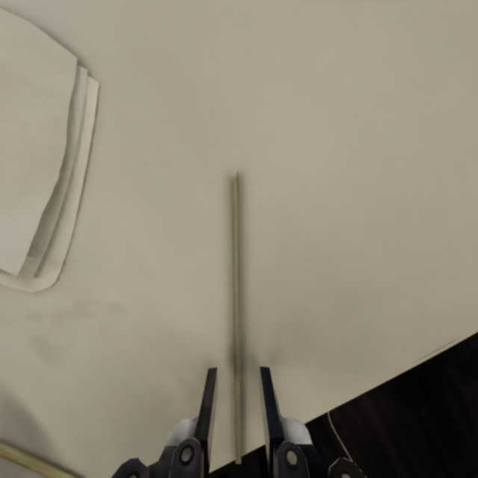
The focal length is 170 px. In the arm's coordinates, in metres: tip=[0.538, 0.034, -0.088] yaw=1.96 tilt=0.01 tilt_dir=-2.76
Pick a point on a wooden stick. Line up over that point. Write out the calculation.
Wooden stick: pixel (15, 453)
Going straight down, the gripper lands at: (239, 367)
Gap right in the picture: about -0.177 m
Gap up in the picture: about -0.079 m
Picture right, in the arm's axes = (cos(yaw), sin(yaw)) = (cos(1.96), sin(1.96)) = (-0.379, 0.925)
Picture up, in the arm's axes = (-sin(yaw), cos(yaw)) = (-0.925, -0.379)
Move = gap right * picture right + gap up * picture up = -0.177 * (-0.379, 0.925) + (-0.079) * (-0.925, -0.379) = (0.140, -0.134) m
Goal = tip + move = (0.538, 0.034) + (0.140, -0.134) = (0.678, -0.100) m
Distance to move = sqrt(0.140^2 + (-0.134)^2) = 0.194 m
Lined up before the move (within 0.02 m)? 0.194 >= 0.02, so no
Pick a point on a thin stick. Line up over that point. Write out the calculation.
Thin stick: pixel (234, 208)
Going straight down, the gripper lands at: (239, 367)
Gap right in the picture: about -0.004 m
Gap up in the picture: about 0.114 m
Picture right, in the arm's axes = (cos(yaw), sin(yaw)) = (cos(1.96), sin(1.96)) = (-0.379, 0.925)
Picture up, in the arm's axes = (-sin(yaw), cos(yaw)) = (-0.925, -0.379)
Move = gap right * picture right + gap up * picture up = -0.004 * (-0.379, 0.925) + 0.114 * (-0.925, -0.379) = (-0.104, -0.047) m
Goal = tip + move = (0.538, 0.034) + (-0.104, -0.047) = (0.434, -0.013) m
Distance to move = sqrt((-0.104)^2 + (-0.047)^2) = 0.114 m
Lined up before the move (within 0.02 m)? 0.114 >= 0.02, so no
